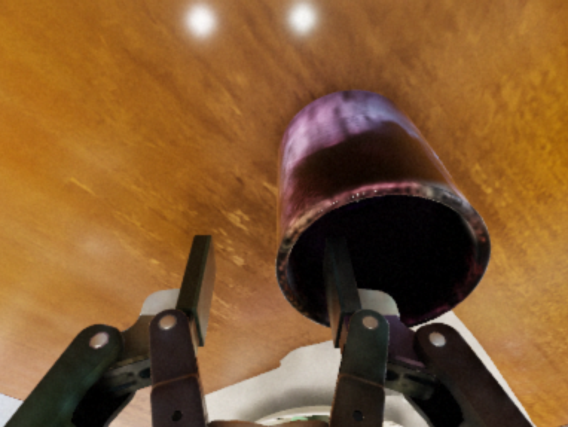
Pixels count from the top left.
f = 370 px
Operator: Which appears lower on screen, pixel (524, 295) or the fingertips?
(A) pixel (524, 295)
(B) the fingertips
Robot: A
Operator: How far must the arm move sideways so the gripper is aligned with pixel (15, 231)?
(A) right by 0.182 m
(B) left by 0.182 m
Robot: B
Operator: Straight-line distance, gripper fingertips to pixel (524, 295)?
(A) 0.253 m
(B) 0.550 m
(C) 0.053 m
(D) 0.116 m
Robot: A
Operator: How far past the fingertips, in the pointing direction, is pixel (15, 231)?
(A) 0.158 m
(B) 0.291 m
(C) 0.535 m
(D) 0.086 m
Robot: D
